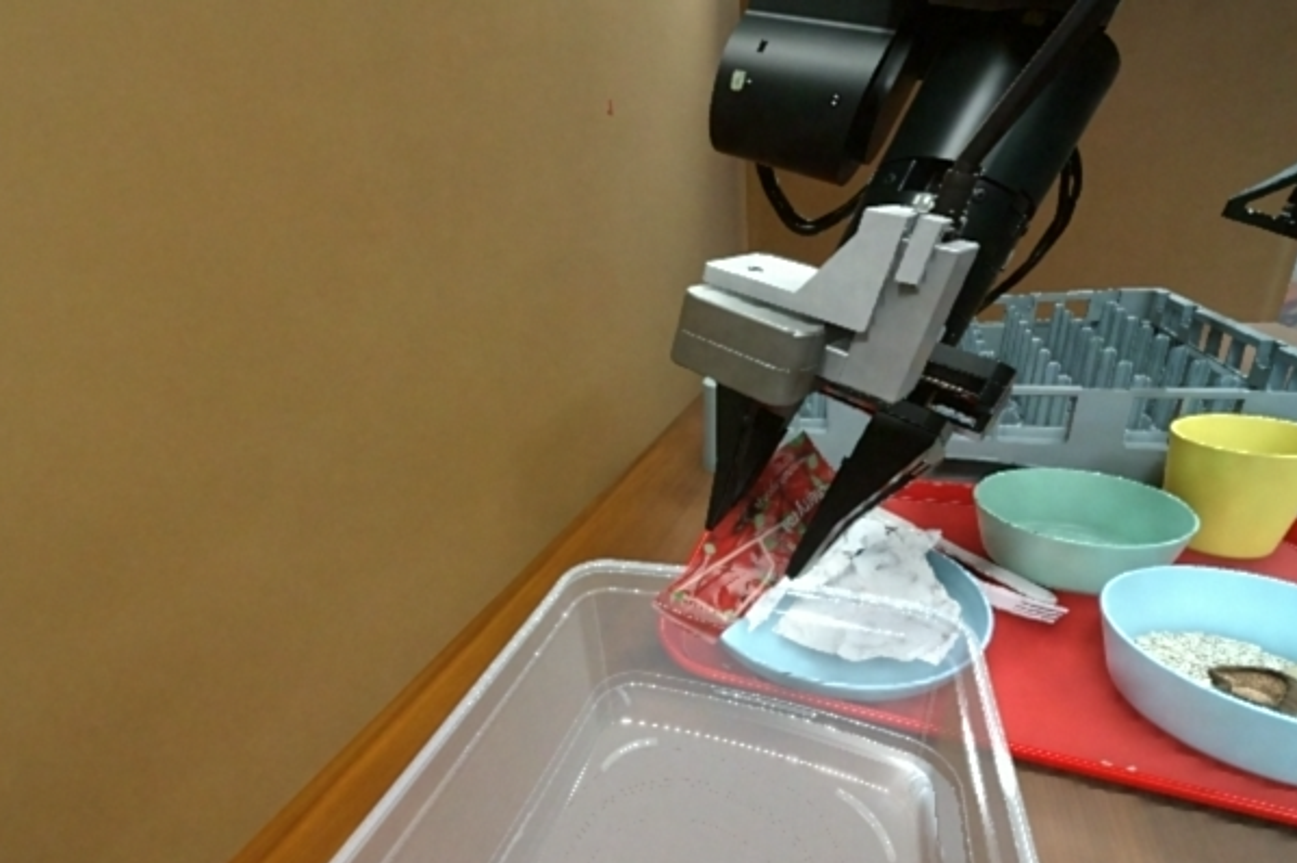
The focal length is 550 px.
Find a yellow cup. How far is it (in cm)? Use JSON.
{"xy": [1239, 491], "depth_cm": 36.3}
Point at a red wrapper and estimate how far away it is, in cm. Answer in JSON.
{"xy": [749, 569], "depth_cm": 23.2}
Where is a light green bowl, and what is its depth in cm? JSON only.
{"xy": [1070, 510], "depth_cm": 43.7}
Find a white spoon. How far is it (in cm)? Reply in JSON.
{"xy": [972, 560], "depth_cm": 40.9}
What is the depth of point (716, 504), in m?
0.244
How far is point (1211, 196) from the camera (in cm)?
84.4
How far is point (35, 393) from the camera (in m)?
0.211
